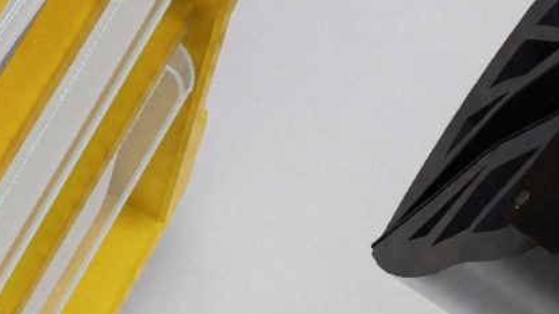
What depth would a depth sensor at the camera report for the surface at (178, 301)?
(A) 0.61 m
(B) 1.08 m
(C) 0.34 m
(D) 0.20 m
A
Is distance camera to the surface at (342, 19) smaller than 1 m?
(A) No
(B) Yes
B
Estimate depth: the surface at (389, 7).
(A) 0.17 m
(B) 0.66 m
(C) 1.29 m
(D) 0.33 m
B
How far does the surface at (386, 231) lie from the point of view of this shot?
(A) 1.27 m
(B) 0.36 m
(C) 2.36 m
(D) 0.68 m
B
